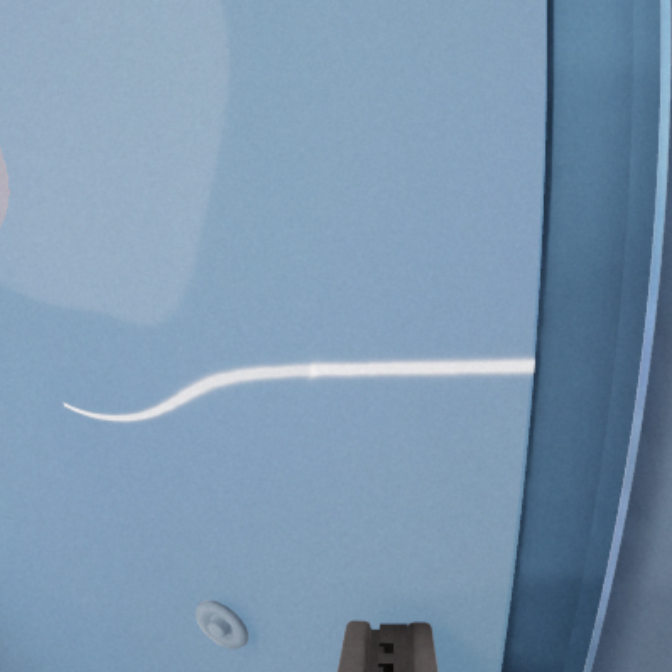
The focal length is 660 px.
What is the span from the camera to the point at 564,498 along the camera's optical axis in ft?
0.250

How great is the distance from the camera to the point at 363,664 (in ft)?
0.268

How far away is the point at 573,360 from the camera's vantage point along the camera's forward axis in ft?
0.232

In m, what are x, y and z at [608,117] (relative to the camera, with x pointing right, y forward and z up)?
(0.028, 0.061, 0.022)

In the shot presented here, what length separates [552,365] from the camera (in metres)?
0.072

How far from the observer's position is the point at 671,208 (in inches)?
2.25

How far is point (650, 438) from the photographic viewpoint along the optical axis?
0.214 feet

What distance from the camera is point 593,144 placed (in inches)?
2.47

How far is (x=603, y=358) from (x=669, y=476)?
0.051ft

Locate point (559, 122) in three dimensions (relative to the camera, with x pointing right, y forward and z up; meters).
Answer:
(0.023, 0.063, 0.022)

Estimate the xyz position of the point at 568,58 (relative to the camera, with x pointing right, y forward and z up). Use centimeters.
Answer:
(2.4, 6.1, 2.9)

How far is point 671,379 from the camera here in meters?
0.063

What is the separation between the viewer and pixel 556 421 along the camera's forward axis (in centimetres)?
7.4

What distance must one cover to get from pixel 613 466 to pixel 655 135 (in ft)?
0.125
